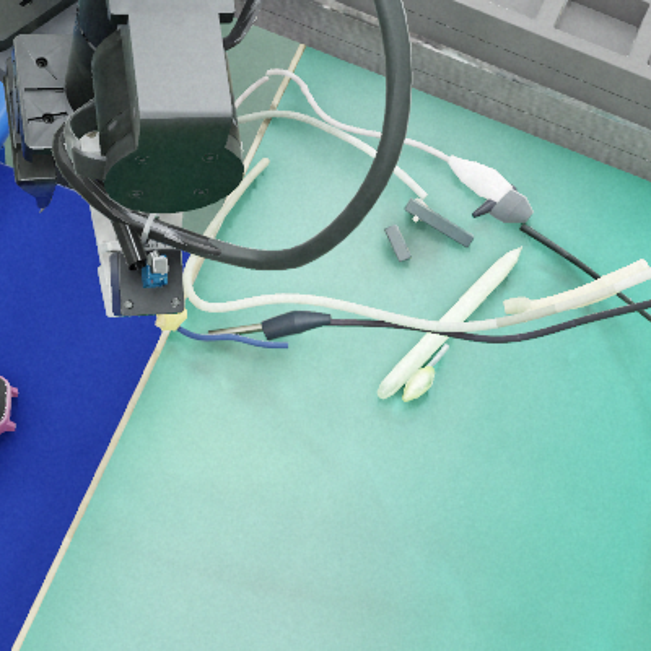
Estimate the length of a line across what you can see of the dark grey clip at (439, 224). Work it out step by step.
True size: about 4.7 cm
Edges: (407, 203), (470, 245)
Apparent size = sqrt((470 - 407)^2 + (245 - 203)^2) = 76 px
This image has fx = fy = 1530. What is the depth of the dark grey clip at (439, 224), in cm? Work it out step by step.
Depth = focal length * true size / apparent size = 1530 * 4.7 / 76 = 94.6 cm
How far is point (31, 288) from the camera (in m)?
1.01
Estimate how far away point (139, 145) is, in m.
0.59
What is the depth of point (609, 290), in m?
0.77
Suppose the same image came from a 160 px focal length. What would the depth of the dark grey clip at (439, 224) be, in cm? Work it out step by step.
Depth = focal length * true size / apparent size = 160 * 4.7 / 76 = 9.9 cm
